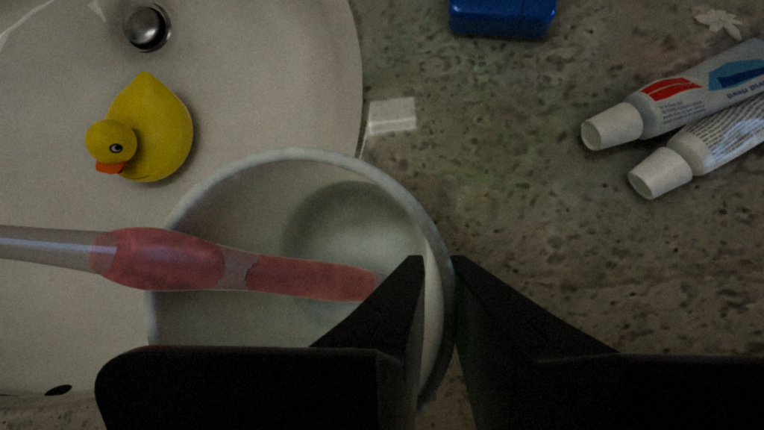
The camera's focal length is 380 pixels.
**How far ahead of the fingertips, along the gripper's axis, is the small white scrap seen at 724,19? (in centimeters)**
Approx. 12.5 centimeters.

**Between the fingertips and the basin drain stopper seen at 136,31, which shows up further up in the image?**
The basin drain stopper seen at 136,31.

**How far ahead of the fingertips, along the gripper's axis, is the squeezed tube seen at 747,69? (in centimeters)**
Approx. 10.2 centimeters.

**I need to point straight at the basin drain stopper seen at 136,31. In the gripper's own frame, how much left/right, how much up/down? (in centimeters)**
25.8 centimeters left; 8.4 centimeters up.

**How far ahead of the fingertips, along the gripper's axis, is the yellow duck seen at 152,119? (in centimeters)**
Approx. 21.1 centimeters.

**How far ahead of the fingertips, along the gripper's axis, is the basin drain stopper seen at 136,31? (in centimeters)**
Approx. 28.0 centimeters.

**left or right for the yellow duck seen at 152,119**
Left.

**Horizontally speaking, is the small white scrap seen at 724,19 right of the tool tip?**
Yep.

